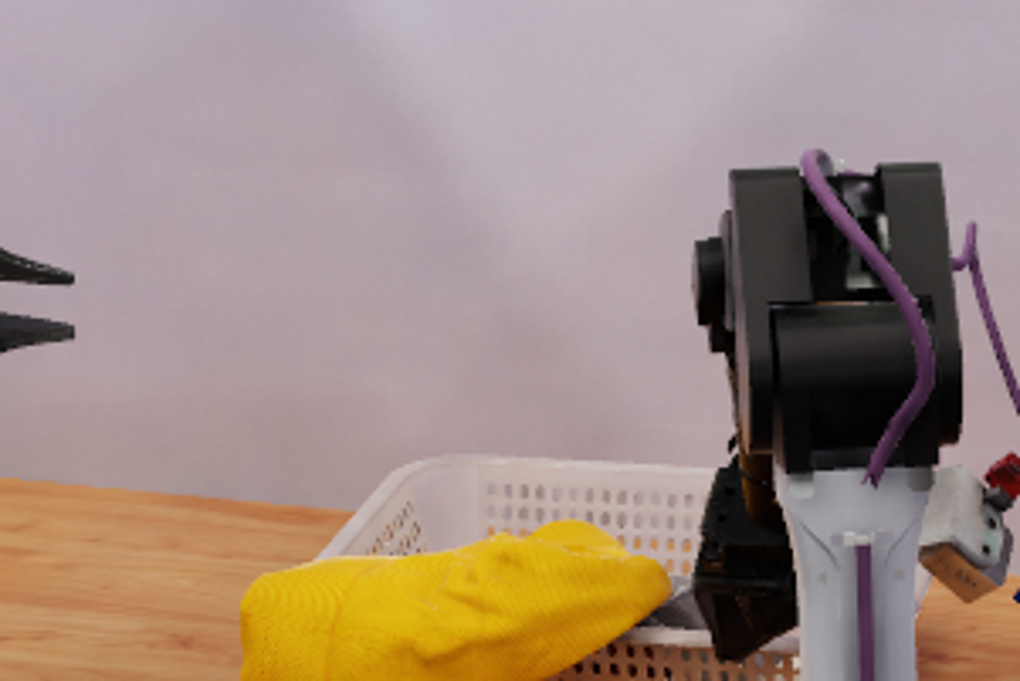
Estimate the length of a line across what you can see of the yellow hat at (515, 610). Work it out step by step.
Physical size: about 23.6 cm
Edge pixels: (244, 655), (670, 586)
Size in pixels = sqrt((670 - 244)^2 + (655 - 586)^2) = 432 px
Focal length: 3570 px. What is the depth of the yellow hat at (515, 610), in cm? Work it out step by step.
Depth = focal length * physical size / size in pixels = 3570 * 23.6 / 432 = 195.0 cm
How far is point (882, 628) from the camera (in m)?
1.51
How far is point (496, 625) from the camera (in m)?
1.91
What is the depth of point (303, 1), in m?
2.33
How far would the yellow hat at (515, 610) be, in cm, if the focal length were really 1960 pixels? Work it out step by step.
Depth = focal length * physical size / size in pixels = 1960 * 23.6 / 432 = 107.1 cm
